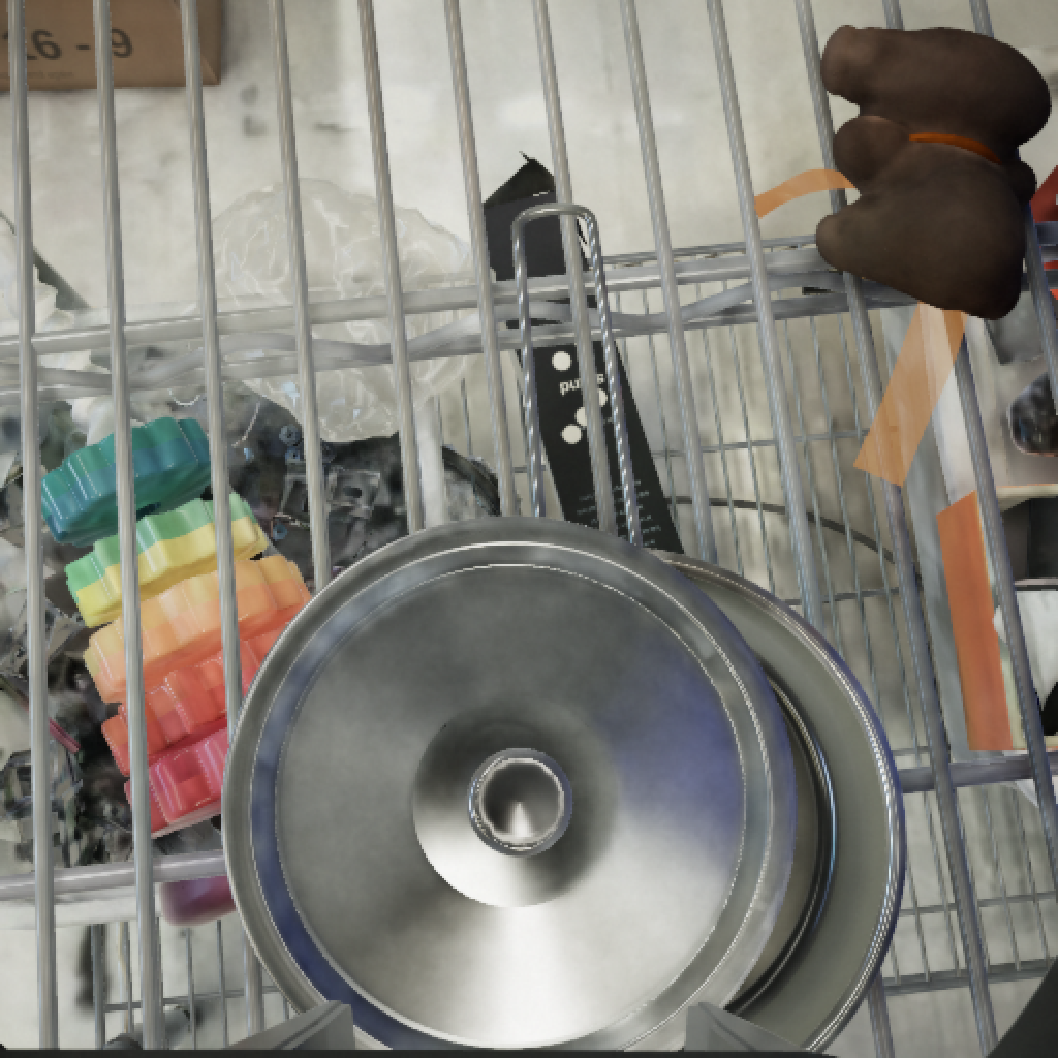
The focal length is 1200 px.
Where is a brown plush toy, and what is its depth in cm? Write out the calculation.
Pixel: (928, 187)
Edge pixels: (779, 184), (1020, 296)
Span in the image = sqrt((1020 - 779)**2 + (296 - 184)**2) = 266 px
Actual span ~ 5.7 cm
Depth = focal length * actual span / span in the image = 1200 * 5.7 / 266 = 25.7 cm
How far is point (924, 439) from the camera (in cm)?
77.8
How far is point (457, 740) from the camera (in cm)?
20.7
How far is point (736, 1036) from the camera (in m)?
0.12
